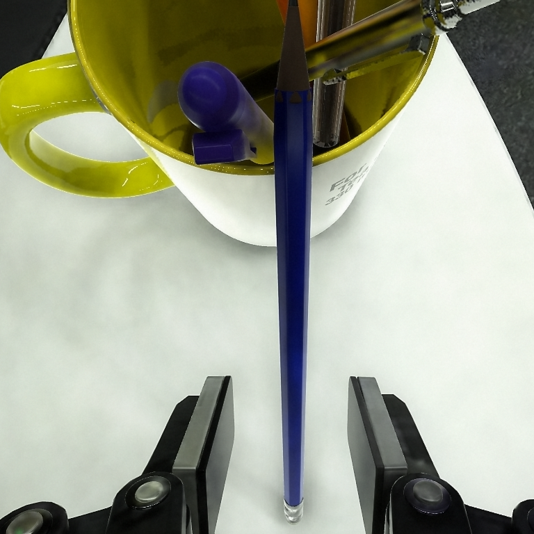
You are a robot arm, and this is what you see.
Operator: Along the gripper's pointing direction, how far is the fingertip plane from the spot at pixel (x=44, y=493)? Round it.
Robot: 4 cm.
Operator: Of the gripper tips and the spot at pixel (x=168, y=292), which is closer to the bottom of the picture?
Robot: The gripper tips.
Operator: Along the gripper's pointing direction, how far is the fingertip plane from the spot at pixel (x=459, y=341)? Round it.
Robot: 6 cm.
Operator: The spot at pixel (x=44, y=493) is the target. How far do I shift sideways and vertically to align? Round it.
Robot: Left 10 cm; down 7 cm.
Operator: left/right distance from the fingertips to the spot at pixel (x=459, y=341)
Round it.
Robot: Right 7 cm.
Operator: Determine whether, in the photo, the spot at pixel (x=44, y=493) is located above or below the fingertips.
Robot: Below.
